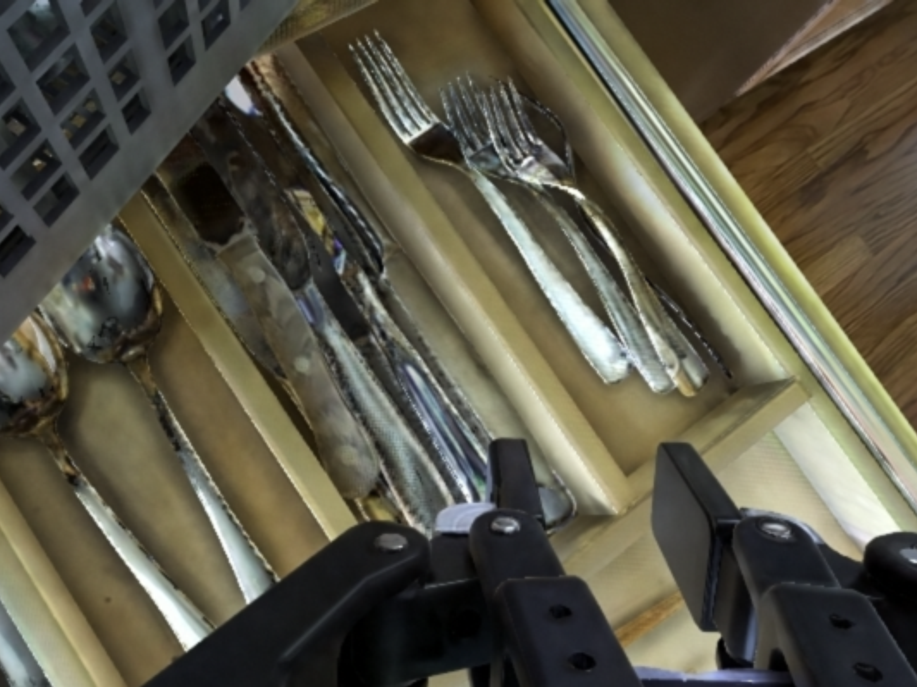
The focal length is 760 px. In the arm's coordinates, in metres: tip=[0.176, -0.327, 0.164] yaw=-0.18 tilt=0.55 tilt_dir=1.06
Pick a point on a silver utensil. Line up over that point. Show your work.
Silver utensil: pixel (448, 441)
Spot straight below the gripper: (456, 501)
Error right in the image ≈ -0.005 m
Error up in the image ≈ 0.022 m
Image right, in the arm's axes = (cos(yaw), sin(yaw)) = (cos(-0.18), sin(-0.18)) = (0.984, -0.179)
Image up, in the arm's axes = (-sin(yaw), cos(yaw)) = (0.179, 0.984)
Move = error right × image right + error up × image up = -0.005 × (0.984, -0.179) + 0.022 × (0.179, 0.984) = (-0.001, 0.023) m
Goal = tip + move = (0.176, -0.327) + (-0.001, 0.023) = (0.175, -0.304) m
Length of the move = √((-0.001)² + 0.023²) = 0.023 m
Lined up to begin with (within 0.02 m)? 0.023 ≥ 0.02, so no
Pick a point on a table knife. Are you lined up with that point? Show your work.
Table knife: pixel (453, 345)
Spot straight below the gripper: (456, 501)
Error right in the image ≈ -0.003 m
Error up in the image ≈ 0.062 m
Image right, in the arm's axes = (cos(yaw), sin(yaw)) = (cos(-0.18), sin(-0.18)) = (0.984, -0.179)
Image up, in the arm's axes = (-sin(yaw), cos(yaw)) = (0.179, 0.984)
Move = error right × image right + error up × image up = -0.003 × (0.984, -0.179) + 0.062 × (0.179, 0.984) = (0.008, 0.062) m
Goal = tip + move = (0.176, -0.327) + (0.008, 0.062) = (0.184, -0.265) m
Length of the move = √(0.008² + 0.062²) = 0.063 m
Lined up (within 0.02 m)? 0.063 ≥ 0.02, so no
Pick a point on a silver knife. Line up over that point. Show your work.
Silver knife: pixel (296, 345)
Spot straight below the gripper: (456, 501)
Error right in the image ≈ -0.066 m
Error up in the image ≈ 0.055 m
Image right, in the arm's axes = (cos(yaw), sin(yaw)) = (cos(-0.18), sin(-0.18)) = (0.984, -0.179)
Image up, in the arm's axes = (-sin(yaw), cos(yaw)) = (0.179, 0.984)
Move = error right × image right + error up × image up = -0.066 × (0.984, -0.179) + 0.055 × (0.179, 0.984) = (-0.055, 0.066) m
Goal = tip + move = (0.176, -0.327) + (-0.055, 0.066) = (0.121, -0.261) m
Length of the move = √((-0.055)² + 0.066²) = 0.086 m
Lined up to begin with (within 0.02 m)? 0.086 ≥ 0.02, so no
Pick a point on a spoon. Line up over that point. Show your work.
Spoon: pixel (36, 372)
Spot straight below the gripper: (456, 501)
Error right in the image ≈ -0.159 m
Error up in the image ≈ 0.040 m
Image right, in the arm's axes = (cos(yaw), sin(yaw)) = (cos(-0.18), sin(-0.18)) = (0.984, -0.179)
Image up, in the arm's axes = (-sin(yaw), cos(yaw)) = (0.179, 0.984)
Move = error right × image right + error up × image up = -0.159 × (0.984, -0.179) + 0.040 × (0.179, 0.984) = (-0.149, 0.068) m
Goal = tip + move = (0.176, -0.327) + (-0.149, 0.068) = (0.027, -0.259) m
Length of the move = √((-0.149)² + 0.068²) = 0.164 m
Lined up to begin with (within 0.02 m)? 0.164 ≥ 0.02, so no
